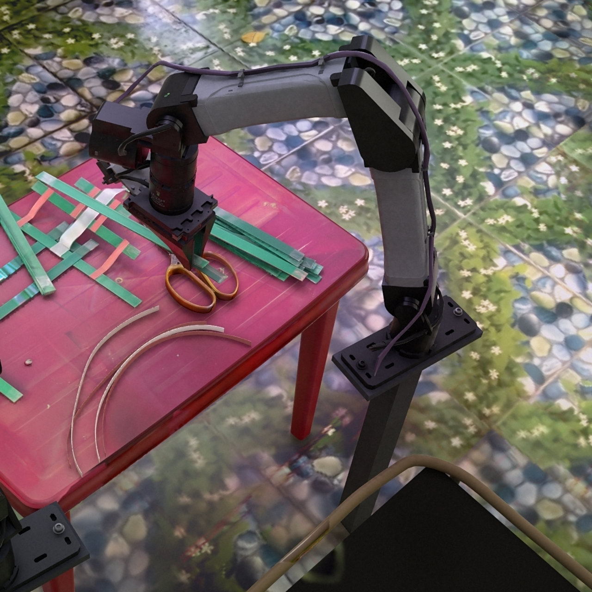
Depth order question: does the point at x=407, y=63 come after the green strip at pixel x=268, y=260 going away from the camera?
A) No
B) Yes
B) Yes

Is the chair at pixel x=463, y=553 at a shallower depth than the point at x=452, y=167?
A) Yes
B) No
A) Yes

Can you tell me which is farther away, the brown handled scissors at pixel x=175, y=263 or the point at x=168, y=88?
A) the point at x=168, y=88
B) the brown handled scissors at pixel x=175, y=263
B) the brown handled scissors at pixel x=175, y=263

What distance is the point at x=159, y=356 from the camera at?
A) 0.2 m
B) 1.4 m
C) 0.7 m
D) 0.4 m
B) 1.4 m

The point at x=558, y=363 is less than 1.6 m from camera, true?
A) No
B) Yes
A) No

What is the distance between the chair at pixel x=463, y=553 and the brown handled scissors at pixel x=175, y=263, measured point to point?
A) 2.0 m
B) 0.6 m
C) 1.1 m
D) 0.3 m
B) 0.6 m

